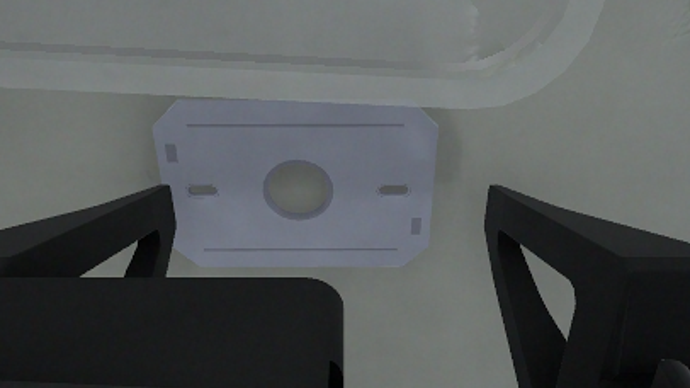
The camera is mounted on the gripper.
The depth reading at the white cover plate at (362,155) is 7 inches.
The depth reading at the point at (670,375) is 3 inches.
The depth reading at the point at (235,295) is 3 inches.
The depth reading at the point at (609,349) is 4 inches.
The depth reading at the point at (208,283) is 4 inches.
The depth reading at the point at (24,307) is 3 inches.
